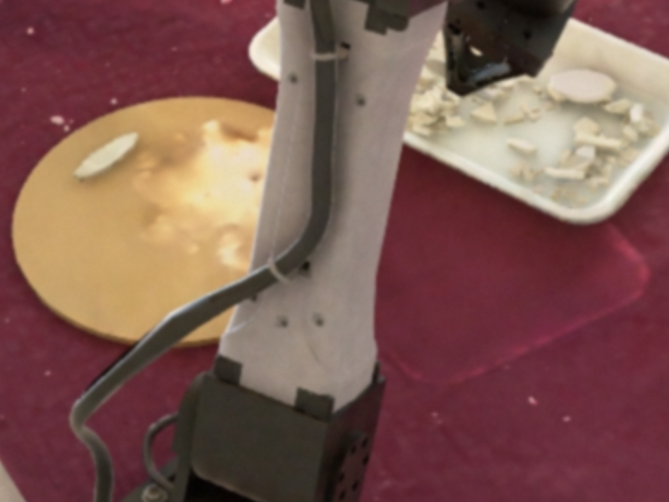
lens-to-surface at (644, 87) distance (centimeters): 133
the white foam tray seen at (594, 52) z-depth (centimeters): 135
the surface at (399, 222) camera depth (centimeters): 128
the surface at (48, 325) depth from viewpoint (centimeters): 123
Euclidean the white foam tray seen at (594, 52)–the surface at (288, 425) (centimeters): 47
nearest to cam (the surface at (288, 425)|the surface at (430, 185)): surface at (288, 425)
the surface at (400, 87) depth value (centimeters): 92
